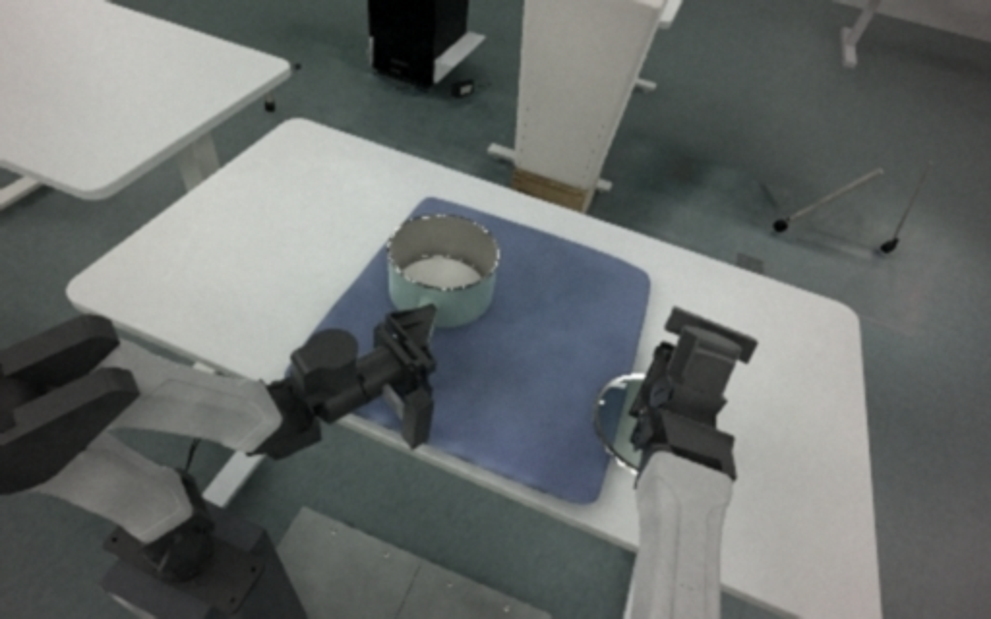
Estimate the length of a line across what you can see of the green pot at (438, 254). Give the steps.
Real span: about 15.6 cm
Edges: (389, 275), (495, 275)
Apparent span = 495 - 389 = 106 px
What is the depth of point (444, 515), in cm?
145.2
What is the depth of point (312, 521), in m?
1.32
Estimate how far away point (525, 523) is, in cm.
146.5
